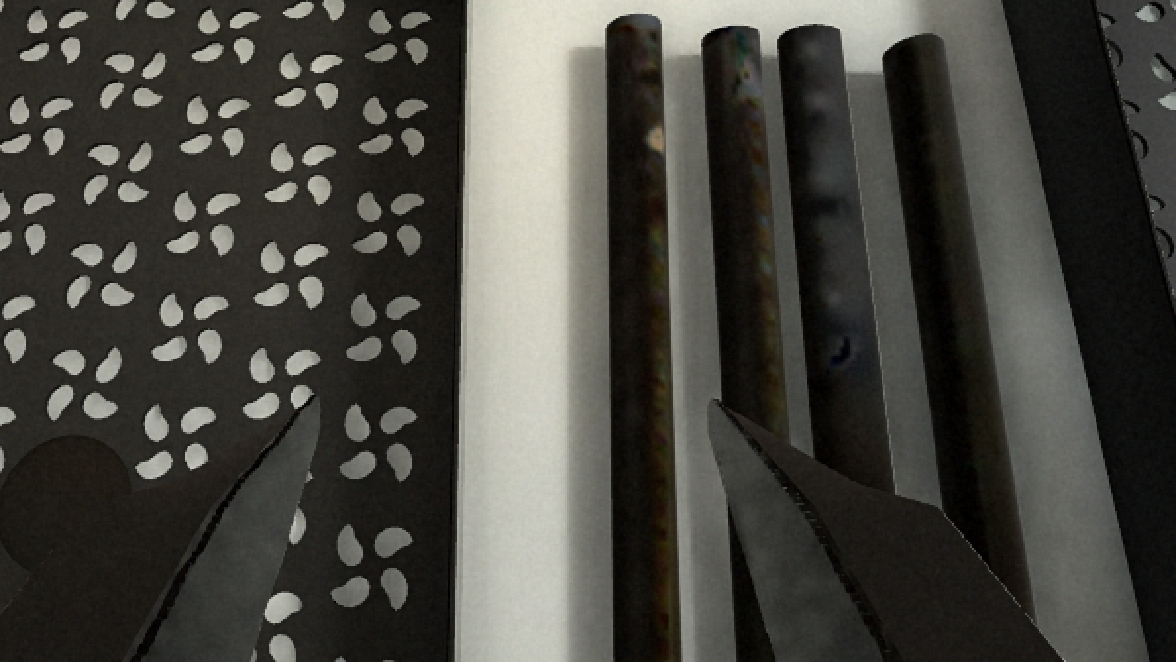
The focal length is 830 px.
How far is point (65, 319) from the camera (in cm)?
23.9
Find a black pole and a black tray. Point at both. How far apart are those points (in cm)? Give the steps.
Black pole: pixel (823, 85), depth ≈ 24.6 cm
Black tray: pixel (1061, 18), depth ≈ 24.6 cm
Gap in the image plane ≈ 7.3 cm
Depth gap = 24.6 − 24.6 = 0.0 cm
Straight-line distance = √(gap in the image plane² + depth gap²) = √(7.3² + 0.0²) = 7.3 cm
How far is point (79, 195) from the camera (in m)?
0.251
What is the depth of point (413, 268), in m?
0.244
